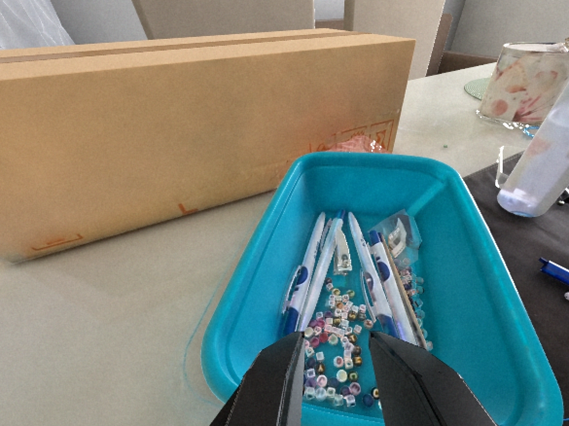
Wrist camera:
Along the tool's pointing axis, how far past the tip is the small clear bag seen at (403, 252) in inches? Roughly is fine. 6in.
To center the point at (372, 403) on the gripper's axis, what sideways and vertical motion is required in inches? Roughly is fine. Right: 1in, down: 3in.
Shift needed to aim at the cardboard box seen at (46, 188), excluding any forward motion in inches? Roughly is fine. Left: 10in, up: 2in.
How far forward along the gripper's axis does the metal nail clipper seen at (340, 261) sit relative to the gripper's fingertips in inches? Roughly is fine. 5in.
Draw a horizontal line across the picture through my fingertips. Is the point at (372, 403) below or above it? Below.
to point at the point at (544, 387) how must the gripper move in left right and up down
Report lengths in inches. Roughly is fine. Right: 3in, down: 1in.
